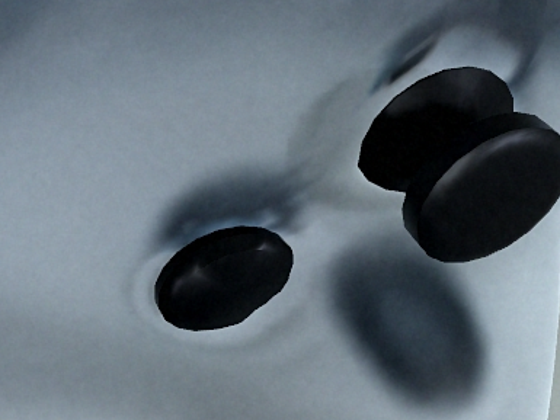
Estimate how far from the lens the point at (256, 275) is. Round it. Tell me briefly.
0.06 m.
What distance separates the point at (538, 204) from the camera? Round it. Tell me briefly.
Estimated at 0.06 m.
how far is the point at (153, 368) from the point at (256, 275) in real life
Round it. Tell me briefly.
The distance is about 0.01 m.
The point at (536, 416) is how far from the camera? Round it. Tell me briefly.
It's about 0.07 m away.
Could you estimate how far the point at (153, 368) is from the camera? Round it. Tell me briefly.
Looks like 0.06 m.
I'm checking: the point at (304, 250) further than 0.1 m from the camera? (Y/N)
N
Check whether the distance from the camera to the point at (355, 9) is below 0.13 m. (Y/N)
Y
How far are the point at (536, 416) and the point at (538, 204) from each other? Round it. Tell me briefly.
It's about 0.02 m.
